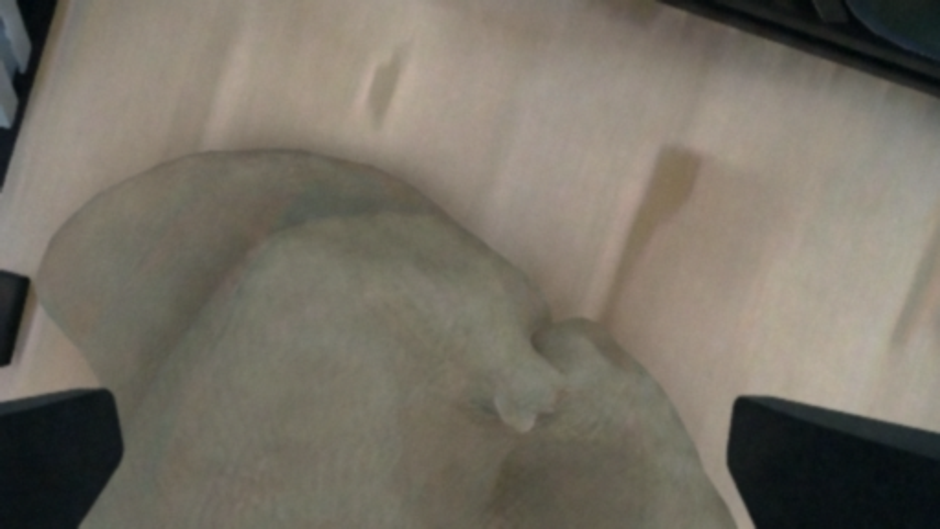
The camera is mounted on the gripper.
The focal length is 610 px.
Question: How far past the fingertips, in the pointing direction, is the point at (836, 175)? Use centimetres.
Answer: 12.8cm along the approach axis.

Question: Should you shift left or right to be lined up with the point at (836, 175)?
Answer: My answer: right.

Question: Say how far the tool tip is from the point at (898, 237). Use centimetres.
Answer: 19.1cm from the fingertips.

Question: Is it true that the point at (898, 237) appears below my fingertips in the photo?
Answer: No.

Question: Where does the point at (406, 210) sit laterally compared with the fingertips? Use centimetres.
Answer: Approximately 0.9cm left.

